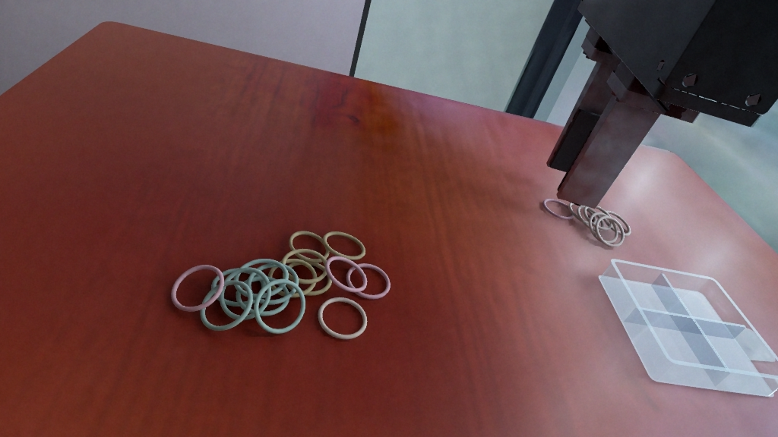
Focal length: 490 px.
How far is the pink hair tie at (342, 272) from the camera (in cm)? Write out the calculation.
True size ≈ 2.0 cm
Edges: (326, 261), (365, 287)
Size in the image = √((365 - 326)² + (287 - 261)²) = 47 px
Depth = focal length · true size / size in the image = 490 · 2.0 / 47 = 20.9 cm
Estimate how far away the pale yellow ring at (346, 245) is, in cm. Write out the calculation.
True size ≈ 2.1 cm
Edges: (323, 239), (365, 251)
Size in the image = √((365 - 323)² + (251 - 239)²) = 44 px
Depth = focal length · true size / size in the image = 490 · 2.1 / 44 = 23.4 cm
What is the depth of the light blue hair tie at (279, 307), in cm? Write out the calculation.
True size ≈ 2.0 cm
Edges: (279, 279), (279, 333)
Size in the image = 333 - 279 = 54 px
Depth = focal length · true size / size in the image = 490 · 2.0 / 54 = 18.1 cm
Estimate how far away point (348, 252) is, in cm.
23.0
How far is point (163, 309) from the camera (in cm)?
17.9
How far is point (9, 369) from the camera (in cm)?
14.8
